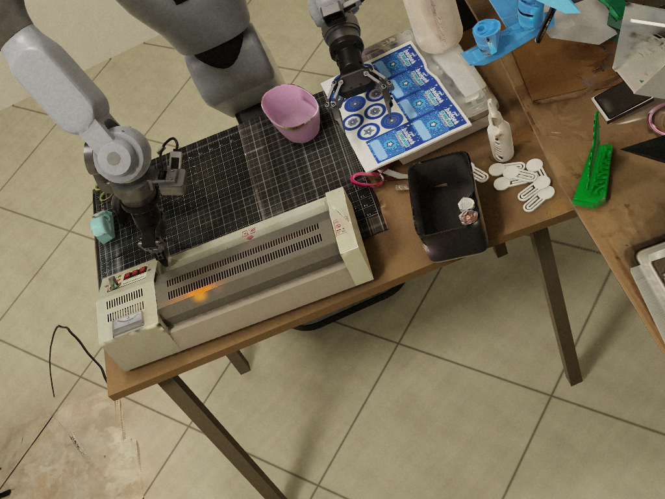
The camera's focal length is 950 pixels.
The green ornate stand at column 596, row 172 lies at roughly 1.7 m from the camera.
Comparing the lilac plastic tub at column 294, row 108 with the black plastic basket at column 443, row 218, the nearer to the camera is the black plastic basket.
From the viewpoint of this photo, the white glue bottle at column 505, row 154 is 1.8 m away.
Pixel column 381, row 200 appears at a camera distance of 1.8 m.
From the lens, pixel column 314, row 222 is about 1.7 m away.
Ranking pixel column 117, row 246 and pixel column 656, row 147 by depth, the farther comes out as pixel column 117, row 246.
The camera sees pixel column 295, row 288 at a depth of 1.7 m.
